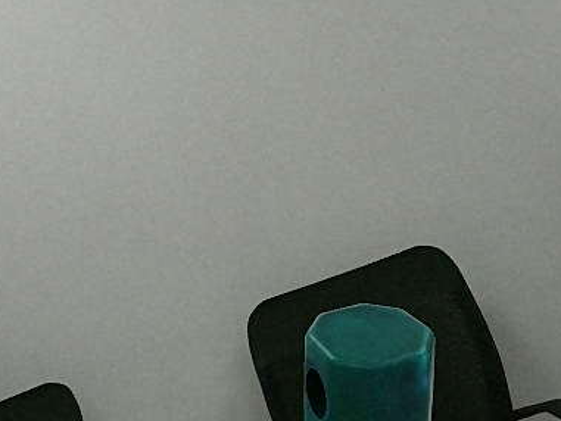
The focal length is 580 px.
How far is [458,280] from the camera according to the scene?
1.194 m

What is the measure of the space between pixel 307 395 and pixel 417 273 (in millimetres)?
1152

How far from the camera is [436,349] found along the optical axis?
3.697 ft

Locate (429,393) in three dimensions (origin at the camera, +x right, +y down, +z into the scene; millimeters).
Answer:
(26, 32, 99)

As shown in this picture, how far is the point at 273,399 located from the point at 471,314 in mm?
434

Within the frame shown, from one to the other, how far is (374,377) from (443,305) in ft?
3.741

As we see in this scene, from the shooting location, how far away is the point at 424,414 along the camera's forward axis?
3.91 inches

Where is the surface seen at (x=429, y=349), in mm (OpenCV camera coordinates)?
(26, 24, 98)

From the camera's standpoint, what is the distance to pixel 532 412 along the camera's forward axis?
1066 mm

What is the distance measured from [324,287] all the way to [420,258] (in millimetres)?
217

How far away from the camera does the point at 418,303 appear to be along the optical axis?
3.883 feet

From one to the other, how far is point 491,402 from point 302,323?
39.6 centimetres

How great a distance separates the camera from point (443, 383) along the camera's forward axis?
1.097 metres

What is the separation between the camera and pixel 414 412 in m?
0.098

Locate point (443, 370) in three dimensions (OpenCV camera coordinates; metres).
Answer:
(0.321, 0.317, 1.107)

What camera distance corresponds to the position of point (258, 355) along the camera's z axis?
114.5 cm

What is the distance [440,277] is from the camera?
1.204 m

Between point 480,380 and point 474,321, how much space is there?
11.6cm
